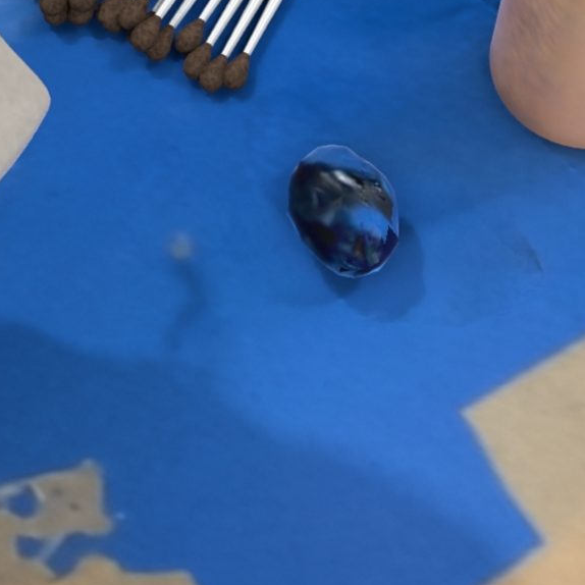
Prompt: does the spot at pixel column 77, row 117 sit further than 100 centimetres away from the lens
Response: No.

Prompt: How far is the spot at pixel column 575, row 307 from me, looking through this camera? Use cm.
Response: 60.6

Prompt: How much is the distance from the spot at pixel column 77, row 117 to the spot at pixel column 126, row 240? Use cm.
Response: 6.9

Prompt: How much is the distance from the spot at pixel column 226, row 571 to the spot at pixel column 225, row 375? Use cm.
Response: 8.9

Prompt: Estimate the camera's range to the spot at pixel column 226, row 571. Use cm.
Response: 57.4

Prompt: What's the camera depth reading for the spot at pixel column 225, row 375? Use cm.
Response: 60.1

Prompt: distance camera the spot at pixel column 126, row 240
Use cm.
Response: 62.3

